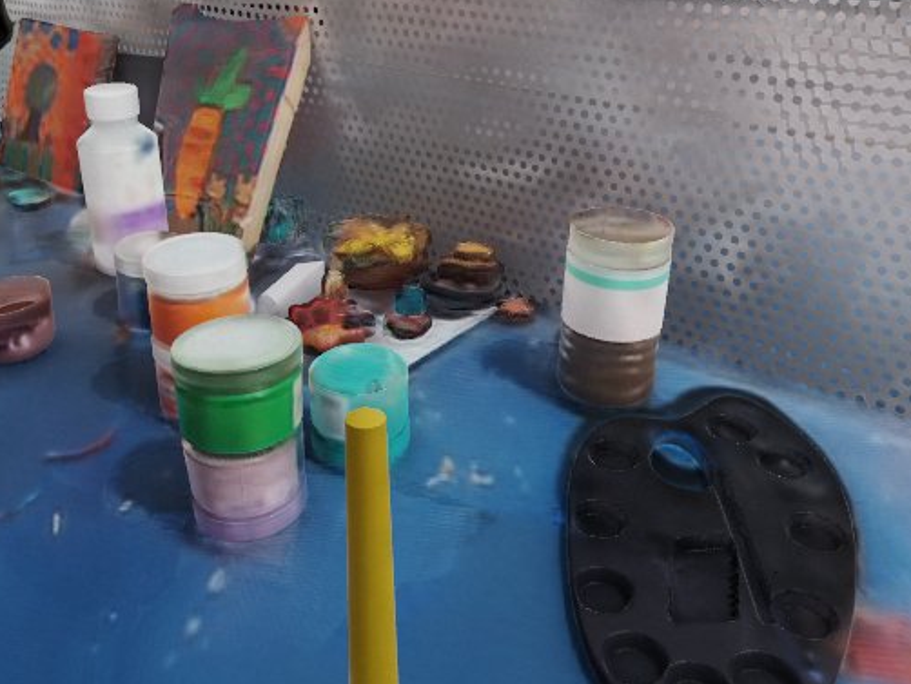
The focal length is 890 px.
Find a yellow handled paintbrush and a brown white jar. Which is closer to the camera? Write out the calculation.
Yellow handled paintbrush: pixel (367, 628), depth ~ 7.2 cm
Brown white jar: pixel (630, 309), depth ~ 53.4 cm
Compare the depths: 7.2 < 53.4
Closer to the camera: yellow handled paintbrush
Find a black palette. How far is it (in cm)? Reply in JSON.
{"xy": [692, 603], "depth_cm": 41.6}
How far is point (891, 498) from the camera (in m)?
0.49
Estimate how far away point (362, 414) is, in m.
0.07
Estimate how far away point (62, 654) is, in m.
0.40
